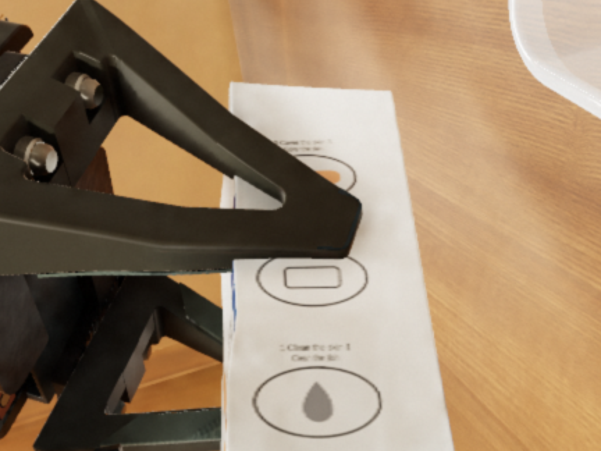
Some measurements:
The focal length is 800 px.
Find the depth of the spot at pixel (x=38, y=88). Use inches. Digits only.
6.1
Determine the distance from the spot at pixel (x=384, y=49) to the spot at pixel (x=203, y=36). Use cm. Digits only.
31.9
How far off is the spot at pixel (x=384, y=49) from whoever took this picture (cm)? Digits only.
47.4
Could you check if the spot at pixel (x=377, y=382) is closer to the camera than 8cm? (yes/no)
no
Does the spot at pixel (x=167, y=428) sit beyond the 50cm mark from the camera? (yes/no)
no
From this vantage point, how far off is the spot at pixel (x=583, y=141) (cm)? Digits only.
33.2
